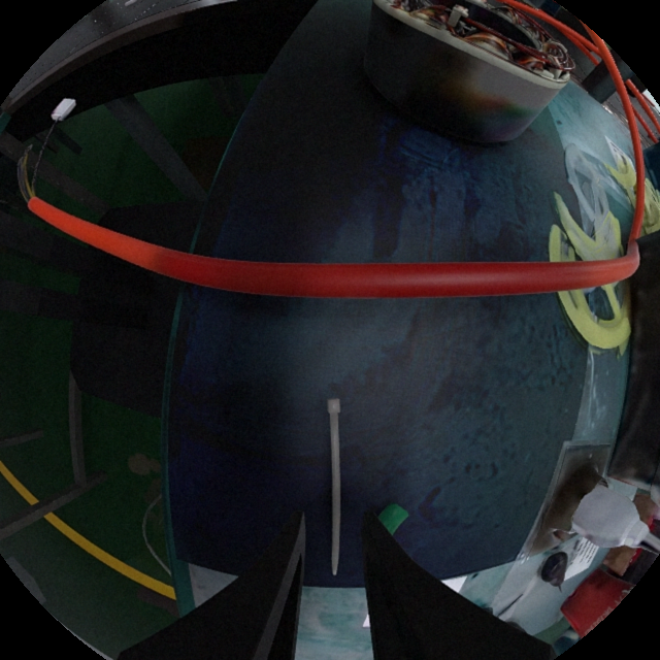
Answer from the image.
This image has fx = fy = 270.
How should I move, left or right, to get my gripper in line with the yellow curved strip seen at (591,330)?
Right
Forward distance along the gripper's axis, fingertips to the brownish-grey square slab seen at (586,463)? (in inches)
~1.0 inches
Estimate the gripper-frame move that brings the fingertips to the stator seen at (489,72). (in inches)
Right by 2.7 inches, up by 7.1 inches and forward by 0.7 inches
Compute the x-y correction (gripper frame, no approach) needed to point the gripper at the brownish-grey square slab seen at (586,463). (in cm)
Right by 16.9 centimetres and down by 2.5 centimetres
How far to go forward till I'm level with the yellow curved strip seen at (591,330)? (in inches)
~1.6 inches
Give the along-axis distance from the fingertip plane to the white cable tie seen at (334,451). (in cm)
~3.1 centimetres
